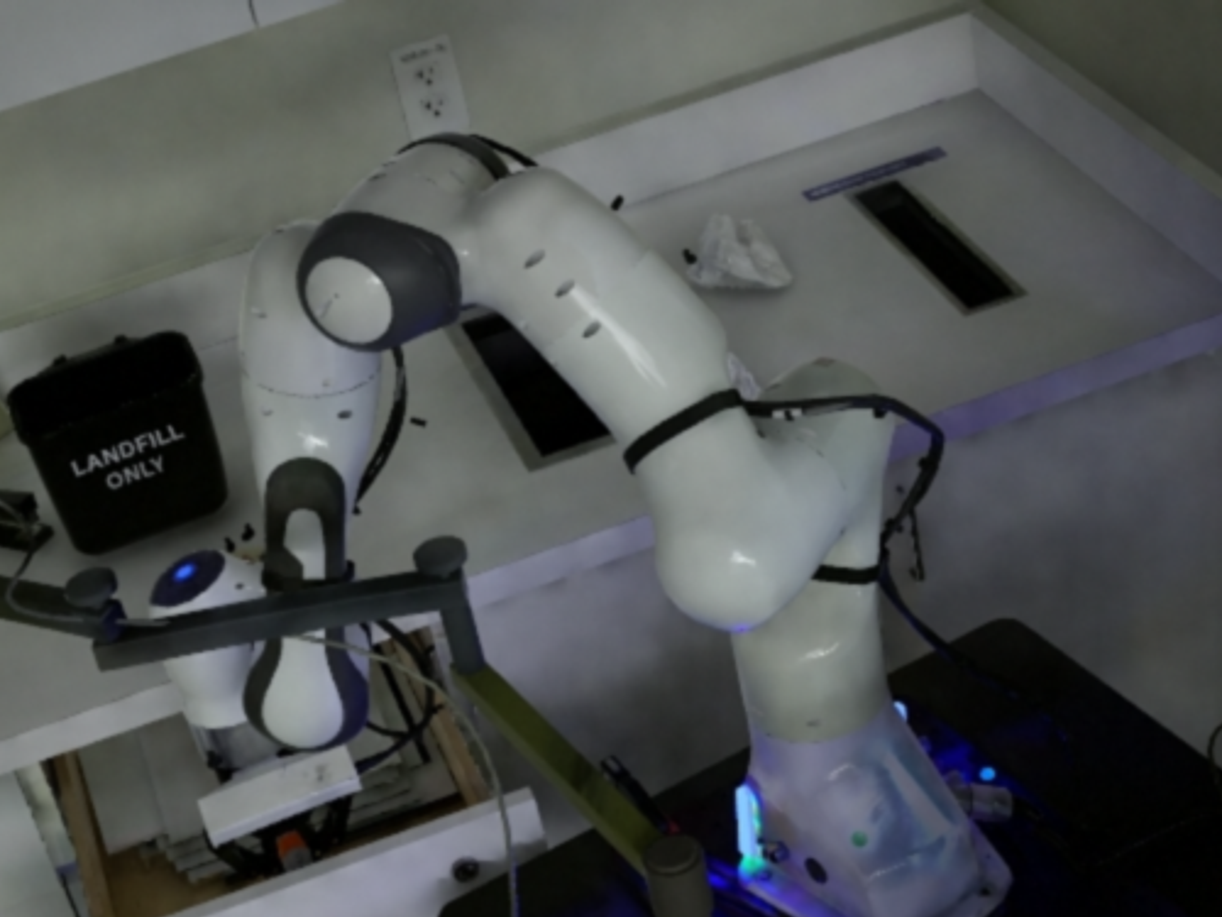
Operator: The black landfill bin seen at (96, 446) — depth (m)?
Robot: approximately 2.45m
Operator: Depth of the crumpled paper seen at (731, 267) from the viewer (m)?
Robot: approximately 2.66m
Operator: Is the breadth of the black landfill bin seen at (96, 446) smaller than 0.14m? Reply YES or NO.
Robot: NO
